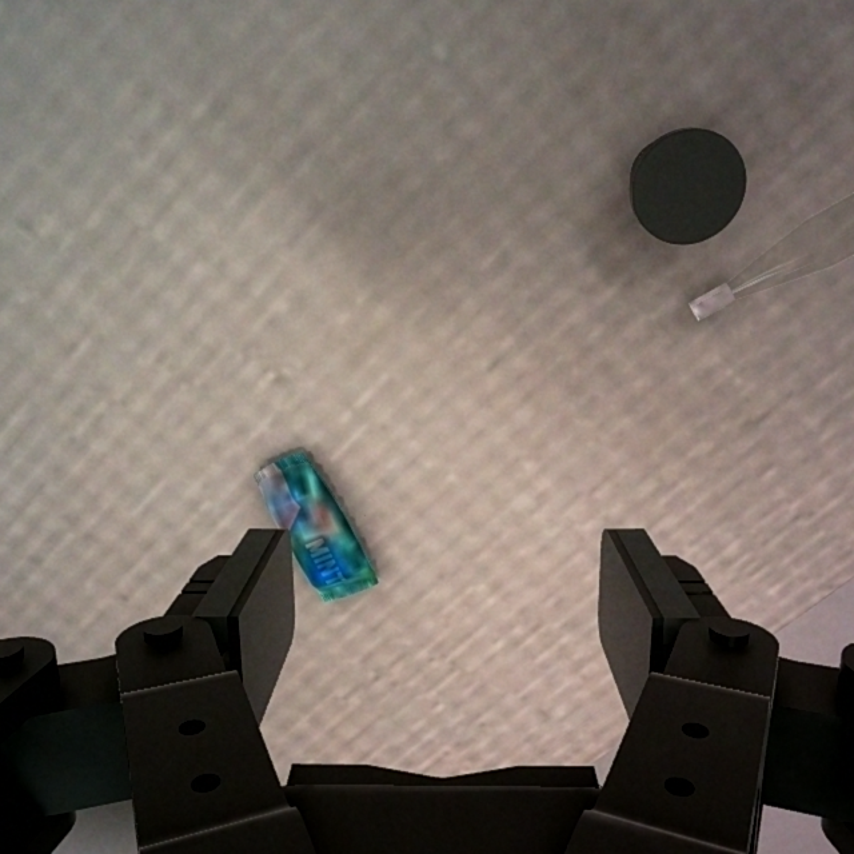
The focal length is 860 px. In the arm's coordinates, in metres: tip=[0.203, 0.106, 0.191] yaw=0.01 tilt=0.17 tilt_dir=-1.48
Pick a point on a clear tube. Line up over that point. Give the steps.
Clear tube: at (811, 242)
Where the gripper would land: (441, 344)
Error right in the picture ≈ 0.107 m
Error up in the picture ≈ 0.035 m
Picture right, in the arm's axes = (cos(yaw), sin(yaw)) = (cos(0.01), sin(0.01)) = (1.000, 0.010)
Picture up, in the arm's axes = (-sin(yaw), cos(yaw)) = (-0.010, 1.000)
Move = error right * picture right + error up * picture up = 0.107 * (1.000, 0.010) + 0.035 * (-0.010, 1.000) = (0.107, 0.036) m
Goal = tip + move = (0.203, 0.106) + (0.107, 0.036) = (0.310, 0.142) m
Distance to move = sqrt(0.107^2 + 0.036^2) = 0.113 m
Already lined up (within 0.02 m)? 0.113 >= 0.02, so no
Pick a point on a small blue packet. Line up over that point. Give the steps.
Small blue packet: at (319, 554)
Where the gripper would land: (441, 344)
Error right in the picture ≈ -0.043 m
Error up in the picture ≈ -0.073 m
Picture right, in the arm's axes = (cos(yaw), sin(yaw)) = (cos(0.01), sin(0.01)) = (1.000, 0.010)
Picture up, in the arm's axes = (-sin(yaw), cos(yaw)) = (-0.010, 1.000)
Move = error right * picture right + error up * picture up = -0.043 * (1.000, 0.010) + (-0.073) * (-0.010, 1.000) = (-0.042, -0.073) m
Goal = tip + move = (0.203, 0.106) + (-0.042, -0.073) = (0.161, 0.033) m
Distance to move = sqrt((-0.042)^2 + (-0.073)^2) = 0.084 m
Already lined up (within 0.02 m)? 0.084 >= 0.02, so no
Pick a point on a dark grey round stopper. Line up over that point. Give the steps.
Dark grey round stopper: at (711, 187)
Where the gripper would land: (441, 344)
Error right in the picture ≈ 0.073 m
Error up in the picture ≈ 0.052 m
Picture right, in the arm's axes = (cos(yaw), sin(yaw)) = (cos(0.01), sin(0.01)) = (1.000, 0.010)
Picture up, in the arm's axes = (-sin(yaw), cos(yaw)) = (-0.010, 1.000)
Move = error right * picture right + error up * picture up = 0.073 * (1.000, 0.010) + 0.052 * (-0.010, 1.000) = (0.072, 0.053) m
Goal = tip + move = (0.203, 0.106) + (0.072, 0.053) = (0.275, 0.159) m
Distance to move = sqrt(0.072^2 + 0.053^2) = 0.089 m
Already lined up (within 0.02 m)? 0.089 >= 0.02, so no
